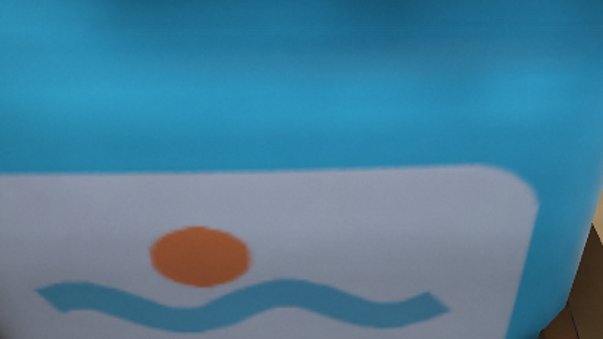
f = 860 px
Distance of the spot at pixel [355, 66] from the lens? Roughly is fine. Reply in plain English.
Along the camera's viewing axis, the spot at pixel [355, 66] is 5 centimetres out.
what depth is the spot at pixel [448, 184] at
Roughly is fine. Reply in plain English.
From the viewpoint of this photo, the spot at pixel [448, 184] is 6 centimetres away.
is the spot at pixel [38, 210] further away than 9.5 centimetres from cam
No
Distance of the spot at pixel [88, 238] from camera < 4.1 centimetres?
No
